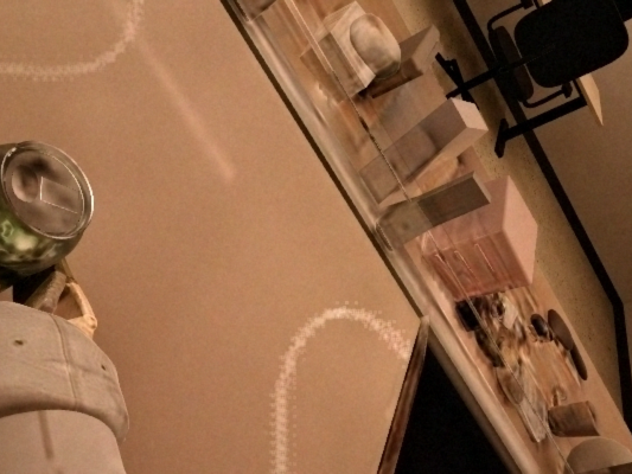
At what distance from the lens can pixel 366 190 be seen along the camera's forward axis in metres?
1.051

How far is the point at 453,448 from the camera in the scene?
1219 millimetres

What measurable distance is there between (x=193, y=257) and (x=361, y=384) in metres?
0.269

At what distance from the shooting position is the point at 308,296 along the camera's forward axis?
2.481 ft

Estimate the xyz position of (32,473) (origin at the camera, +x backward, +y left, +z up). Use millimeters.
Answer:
(-244, 100, -84)

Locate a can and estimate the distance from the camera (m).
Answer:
(34, 183), 0.349 m

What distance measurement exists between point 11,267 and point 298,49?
99.1cm

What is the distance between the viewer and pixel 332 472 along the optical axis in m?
0.679

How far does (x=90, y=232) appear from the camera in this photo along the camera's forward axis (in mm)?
533

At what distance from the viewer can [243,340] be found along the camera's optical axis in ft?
2.096

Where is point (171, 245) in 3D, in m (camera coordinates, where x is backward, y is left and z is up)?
(-0.604, 0.126, -0.008)

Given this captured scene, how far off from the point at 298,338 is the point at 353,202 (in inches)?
13.17

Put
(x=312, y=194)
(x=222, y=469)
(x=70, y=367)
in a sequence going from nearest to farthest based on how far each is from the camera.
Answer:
1. (x=70, y=367)
2. (x=222, y=469)
3. (x=312, y=194)

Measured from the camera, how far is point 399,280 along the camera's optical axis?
1.039m

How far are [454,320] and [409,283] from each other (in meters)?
0.400

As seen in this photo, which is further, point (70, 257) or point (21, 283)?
point (70, 257)

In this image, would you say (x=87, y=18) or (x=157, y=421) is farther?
(x=87, y=18)

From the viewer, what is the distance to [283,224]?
76.7cm
